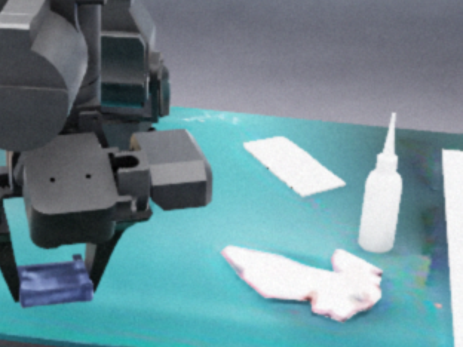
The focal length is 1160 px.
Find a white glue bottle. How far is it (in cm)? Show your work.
Pixel: (385, 217)
Opposite edges: (363, 201), (398, 206)
Apparent span = sqrt((398 - 363)^2 + (206 - 201)^2) = 35 px
Actual span: about 2.7 cm
Depth = focal length * actual span / apparent span = 1160 * 2.7 / 35 = 89.5 cm
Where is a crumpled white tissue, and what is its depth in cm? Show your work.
Pixel: (322, 285)
Opposite edges: (224, 248), (379, 298)
Apparent span = sqrt((379 - 224)^2 + (298 - 248)^2) = 163 px
Actual span: about 12.7 cm
Depth = focal length * actual span / apparent span = 1160 * 12.7 / 163 = 90.4 cm
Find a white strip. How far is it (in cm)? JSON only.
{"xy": [290, 165], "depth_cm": 104.4}
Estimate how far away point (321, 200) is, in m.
0.990
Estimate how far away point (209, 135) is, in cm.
110.6
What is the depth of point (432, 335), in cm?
81.3
